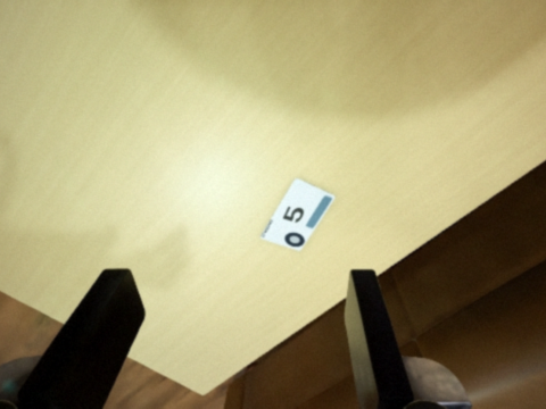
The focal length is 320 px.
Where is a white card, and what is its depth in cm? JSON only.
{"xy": [300, 223], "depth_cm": 35.6}
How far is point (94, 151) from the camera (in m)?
0.320
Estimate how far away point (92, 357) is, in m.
0.076
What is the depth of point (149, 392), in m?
1.267
